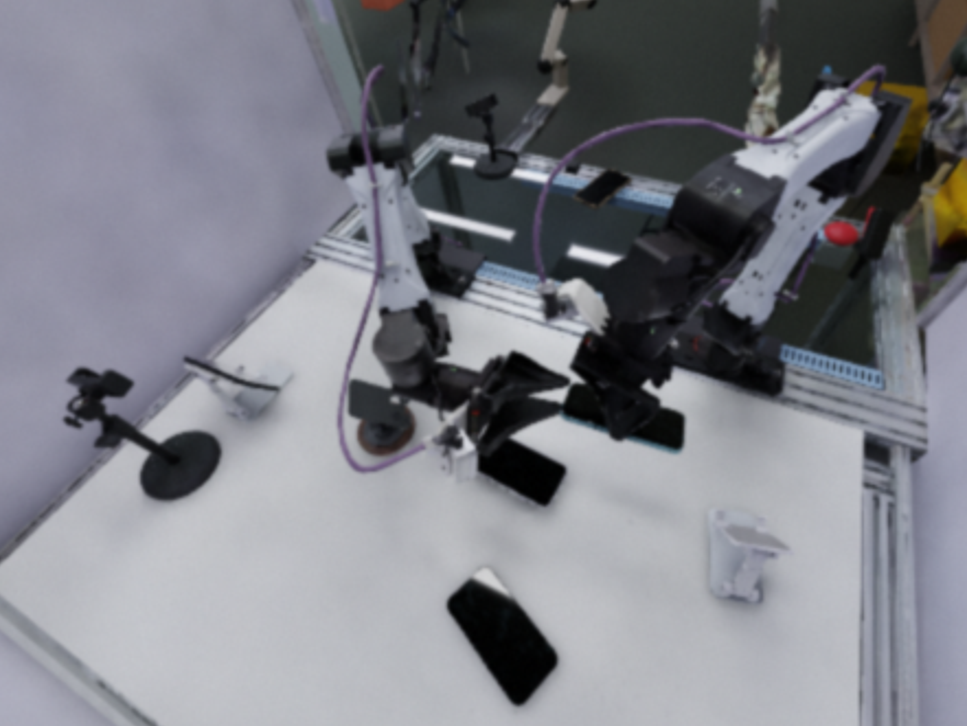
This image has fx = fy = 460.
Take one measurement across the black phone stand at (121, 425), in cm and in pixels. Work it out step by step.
True size: about 21.0 cm
Edge pixels: (76, 394), (204, 482)
Apparent size = sqrt((204 - 76)^2 + (482 - 394)^2) = 155 px
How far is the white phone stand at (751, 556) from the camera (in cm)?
57.2
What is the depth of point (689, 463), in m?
0.704
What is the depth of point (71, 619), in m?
0.616
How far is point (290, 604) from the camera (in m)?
0.614
